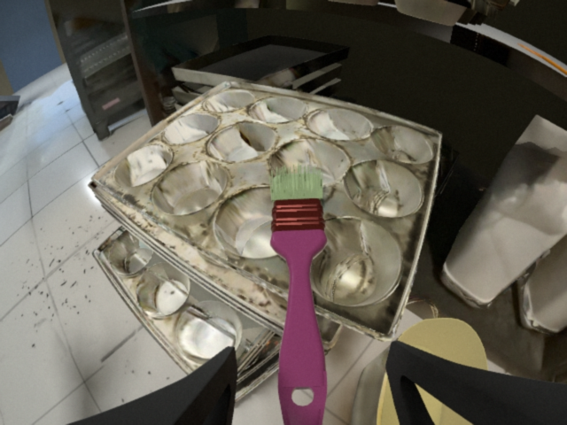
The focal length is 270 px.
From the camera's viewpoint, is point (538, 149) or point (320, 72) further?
point (320, 72)

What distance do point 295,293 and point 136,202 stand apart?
0.591ft

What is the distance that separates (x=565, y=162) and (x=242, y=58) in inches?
29.51

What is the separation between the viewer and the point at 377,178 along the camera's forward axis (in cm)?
26.3

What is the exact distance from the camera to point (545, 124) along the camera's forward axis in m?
0.21

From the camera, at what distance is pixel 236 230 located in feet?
0.79

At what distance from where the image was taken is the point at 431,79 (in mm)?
574

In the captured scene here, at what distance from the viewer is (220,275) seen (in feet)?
0.72

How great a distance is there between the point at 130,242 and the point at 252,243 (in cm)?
22.8

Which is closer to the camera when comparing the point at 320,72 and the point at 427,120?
the point at 427,120

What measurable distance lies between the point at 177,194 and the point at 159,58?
0.69 metres

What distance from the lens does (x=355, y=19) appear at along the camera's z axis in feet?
1.99

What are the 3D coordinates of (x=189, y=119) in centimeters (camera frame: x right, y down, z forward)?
(-13.1, -12.8, 34.6)

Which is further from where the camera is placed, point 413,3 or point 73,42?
point 73,42

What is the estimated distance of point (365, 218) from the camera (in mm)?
208

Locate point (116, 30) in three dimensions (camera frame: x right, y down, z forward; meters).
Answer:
(-0.573, -0.625, 0.657)

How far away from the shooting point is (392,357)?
8.7 centimetres
